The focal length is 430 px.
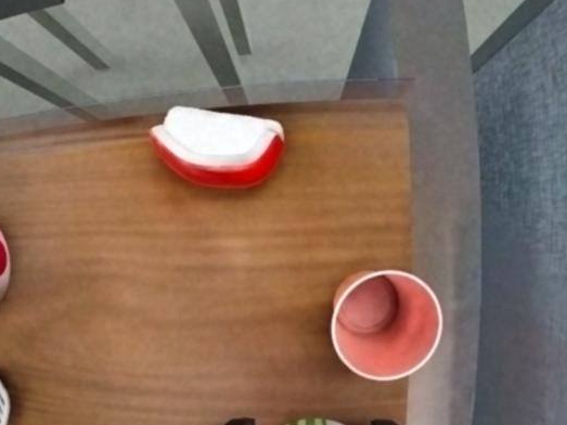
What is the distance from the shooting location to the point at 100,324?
0.211m

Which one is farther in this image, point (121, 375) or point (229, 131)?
point (121, 375)

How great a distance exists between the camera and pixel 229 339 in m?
0.208

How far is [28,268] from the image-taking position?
21.4 centimetres

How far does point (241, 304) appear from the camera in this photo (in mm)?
209

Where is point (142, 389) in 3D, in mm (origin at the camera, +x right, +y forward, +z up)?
(-76, 209, -94)

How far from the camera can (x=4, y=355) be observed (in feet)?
0.698

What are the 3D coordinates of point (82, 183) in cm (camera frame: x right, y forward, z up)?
(-10.8, 21.5, 1.5)

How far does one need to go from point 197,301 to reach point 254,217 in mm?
51

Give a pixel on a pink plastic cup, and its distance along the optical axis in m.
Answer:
(369, 305), 0.205 m

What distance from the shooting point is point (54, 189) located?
0.706 feet

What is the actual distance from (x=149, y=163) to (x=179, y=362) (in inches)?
4.06

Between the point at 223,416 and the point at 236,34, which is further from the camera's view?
the point at 236,34

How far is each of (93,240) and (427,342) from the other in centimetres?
17.0

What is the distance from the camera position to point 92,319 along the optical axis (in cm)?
21.1

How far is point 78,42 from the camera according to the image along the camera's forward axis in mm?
799

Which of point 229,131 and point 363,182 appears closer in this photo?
point 229,131

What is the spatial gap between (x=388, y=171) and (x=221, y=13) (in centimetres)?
43.8
